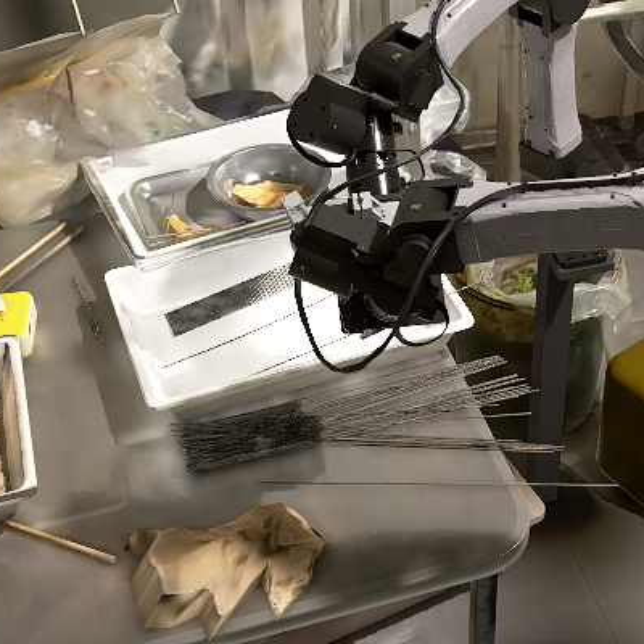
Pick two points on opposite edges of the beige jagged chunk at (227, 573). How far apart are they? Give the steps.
Real size: about 18.8 cm
Endpoints: (130, 592), (316, 557)
Size in the image = sqrt((316 - 130)^2 + (592 - 557)^2) = 189 px
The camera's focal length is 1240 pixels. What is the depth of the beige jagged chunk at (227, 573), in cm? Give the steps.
Depth = focal length * real size / size in the image = 1240 * 18.8 / 189 = 123.3 cm
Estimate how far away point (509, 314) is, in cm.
200.5
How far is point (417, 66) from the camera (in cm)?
130.9
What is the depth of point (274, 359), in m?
1.526
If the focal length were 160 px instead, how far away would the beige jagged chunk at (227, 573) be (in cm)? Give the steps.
Depth = focal length * real size / size in the image = 160 * 18.8 / 189 = 15.9 cm
